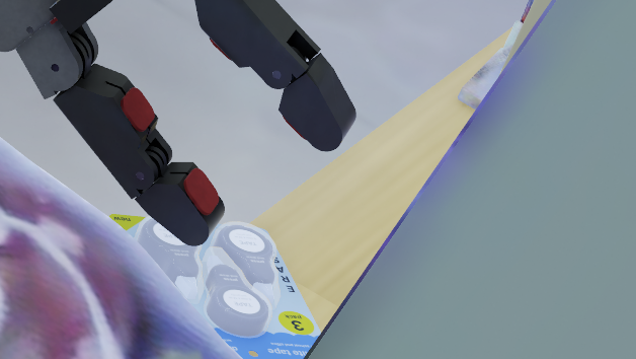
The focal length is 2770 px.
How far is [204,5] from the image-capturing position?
185.1 centimetres

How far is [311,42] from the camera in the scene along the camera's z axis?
188.2 cm

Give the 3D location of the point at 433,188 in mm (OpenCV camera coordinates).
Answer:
(31, 2, 747)

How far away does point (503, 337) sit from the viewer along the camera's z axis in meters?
0.730

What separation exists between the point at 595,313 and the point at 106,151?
3.959 feet

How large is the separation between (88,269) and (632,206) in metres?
0.501

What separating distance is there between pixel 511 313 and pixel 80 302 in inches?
18.90

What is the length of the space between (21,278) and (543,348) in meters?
0.486

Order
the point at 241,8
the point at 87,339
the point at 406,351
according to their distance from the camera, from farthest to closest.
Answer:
1. the point at 241,8
2. the point at 87,339
3. the point at 406,351

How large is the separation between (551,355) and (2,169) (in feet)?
1.785

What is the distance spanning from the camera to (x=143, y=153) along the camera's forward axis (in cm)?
191.6

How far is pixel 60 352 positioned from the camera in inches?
45.81

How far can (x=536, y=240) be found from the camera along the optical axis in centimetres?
74.0

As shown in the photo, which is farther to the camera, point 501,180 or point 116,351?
point 116,351

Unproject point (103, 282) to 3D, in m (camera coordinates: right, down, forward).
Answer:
(-0.093, 0.045, 1.208)

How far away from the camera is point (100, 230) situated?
123.5cm

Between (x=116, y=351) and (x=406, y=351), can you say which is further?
(x=116, y=351)

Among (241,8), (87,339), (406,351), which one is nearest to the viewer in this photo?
(406,351)

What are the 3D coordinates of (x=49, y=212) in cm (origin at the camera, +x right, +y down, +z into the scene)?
(-11.9, 1.5, 122.3)

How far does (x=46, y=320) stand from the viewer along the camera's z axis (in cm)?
116.9

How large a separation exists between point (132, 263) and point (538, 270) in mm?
515

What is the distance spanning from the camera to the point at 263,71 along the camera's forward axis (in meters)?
1.860
